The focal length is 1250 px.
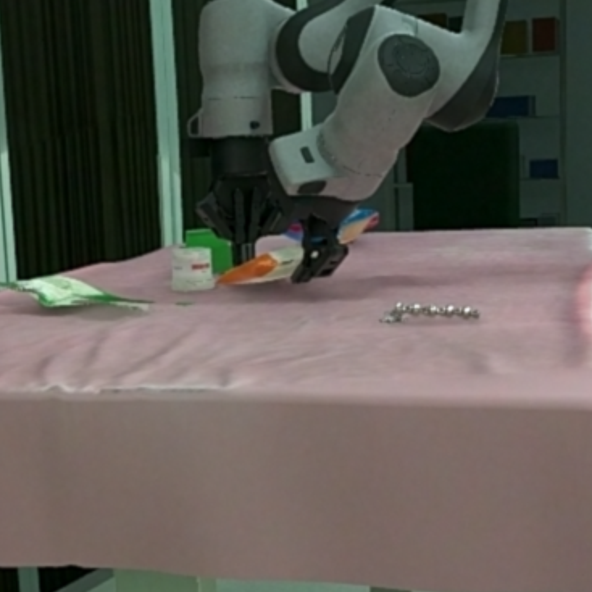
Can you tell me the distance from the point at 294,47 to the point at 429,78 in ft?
0.87

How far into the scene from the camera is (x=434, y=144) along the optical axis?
296.1 centimetres

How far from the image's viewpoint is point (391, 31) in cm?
131.7

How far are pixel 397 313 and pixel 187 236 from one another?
1.928 feet

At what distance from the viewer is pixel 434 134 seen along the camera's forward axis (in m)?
2.96

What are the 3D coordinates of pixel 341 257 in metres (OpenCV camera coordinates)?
(0.051, -0.044, 1.441)

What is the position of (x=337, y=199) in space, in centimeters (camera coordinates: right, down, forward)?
(4.6, -10.7, 139.5)

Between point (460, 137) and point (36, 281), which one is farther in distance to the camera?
point (460, 137)

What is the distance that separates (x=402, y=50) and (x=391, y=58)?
0.02 m

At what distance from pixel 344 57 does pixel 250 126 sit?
26.1 cm

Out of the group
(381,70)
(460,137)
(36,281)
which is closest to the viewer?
(381,70)

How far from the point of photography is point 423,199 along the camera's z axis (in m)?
3.01

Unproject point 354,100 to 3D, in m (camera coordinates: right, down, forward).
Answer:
(0.059, -0.199, 1.298)

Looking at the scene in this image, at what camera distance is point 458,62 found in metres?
1.36

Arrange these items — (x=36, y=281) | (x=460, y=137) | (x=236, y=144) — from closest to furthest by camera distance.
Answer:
(x=36, y=281)
(x=236, y=144)
(x=460, y=137)

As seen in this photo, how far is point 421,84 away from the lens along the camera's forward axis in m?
1.27

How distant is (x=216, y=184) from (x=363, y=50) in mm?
339

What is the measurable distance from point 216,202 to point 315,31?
25.8 centimetres

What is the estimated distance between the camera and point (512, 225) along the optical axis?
2787mm

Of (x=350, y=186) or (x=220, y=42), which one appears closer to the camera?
(x=350, y=186)

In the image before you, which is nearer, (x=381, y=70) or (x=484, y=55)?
(x=381, y=70)

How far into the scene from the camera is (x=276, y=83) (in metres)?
1.60

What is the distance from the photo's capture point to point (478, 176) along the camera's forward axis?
2851 millimetres
